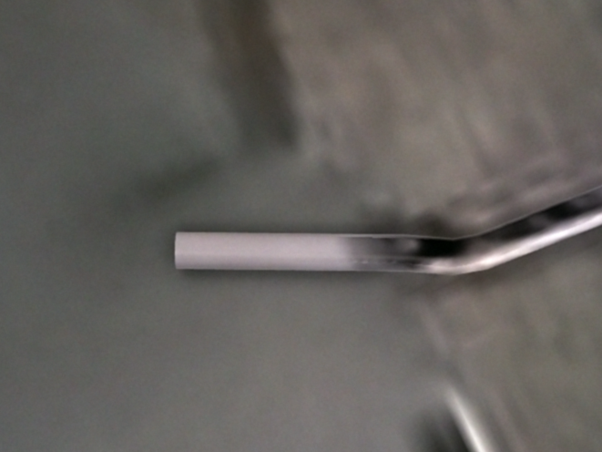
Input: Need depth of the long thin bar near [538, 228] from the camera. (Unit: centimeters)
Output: 97.3
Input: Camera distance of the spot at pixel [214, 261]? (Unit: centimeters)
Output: 97.7
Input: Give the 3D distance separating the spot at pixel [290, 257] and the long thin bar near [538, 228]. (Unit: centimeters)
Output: 8.7
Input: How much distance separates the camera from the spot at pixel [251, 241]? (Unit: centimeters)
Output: 97.6
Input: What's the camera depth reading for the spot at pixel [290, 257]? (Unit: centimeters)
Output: 97.5
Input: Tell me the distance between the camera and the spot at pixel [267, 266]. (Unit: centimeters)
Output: 97.8
